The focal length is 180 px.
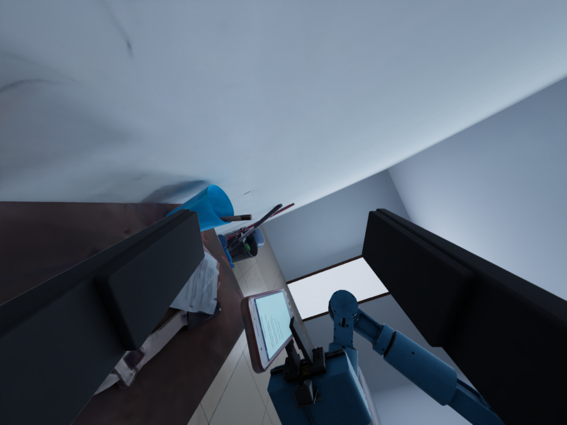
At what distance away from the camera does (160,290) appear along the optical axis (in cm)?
5.1

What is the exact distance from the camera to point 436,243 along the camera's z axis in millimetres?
47

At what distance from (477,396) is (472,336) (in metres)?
0.648

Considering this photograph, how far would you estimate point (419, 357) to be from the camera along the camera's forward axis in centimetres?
41.3

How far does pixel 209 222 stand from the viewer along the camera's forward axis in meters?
0.286

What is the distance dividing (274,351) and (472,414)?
19.09 inches

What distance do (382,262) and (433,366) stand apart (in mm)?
560

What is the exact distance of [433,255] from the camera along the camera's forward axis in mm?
43

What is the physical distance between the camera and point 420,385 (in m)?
0.401

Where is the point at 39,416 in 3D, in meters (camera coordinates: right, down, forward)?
(-0.038, 0.032, 0.028)

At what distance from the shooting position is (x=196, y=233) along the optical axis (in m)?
0.072

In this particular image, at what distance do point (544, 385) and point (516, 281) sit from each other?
0.015 m

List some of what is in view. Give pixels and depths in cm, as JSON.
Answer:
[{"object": "smartphone", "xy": [267, 306], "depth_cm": 24.9}]

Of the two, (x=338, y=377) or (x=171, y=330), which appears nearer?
(x=171, y=330)

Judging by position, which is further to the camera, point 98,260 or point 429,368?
point 429,368

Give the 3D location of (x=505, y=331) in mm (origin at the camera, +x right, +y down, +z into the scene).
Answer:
(40, 21, 32)

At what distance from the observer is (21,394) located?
0.026 m

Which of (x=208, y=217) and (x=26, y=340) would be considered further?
(x=208, y=217)
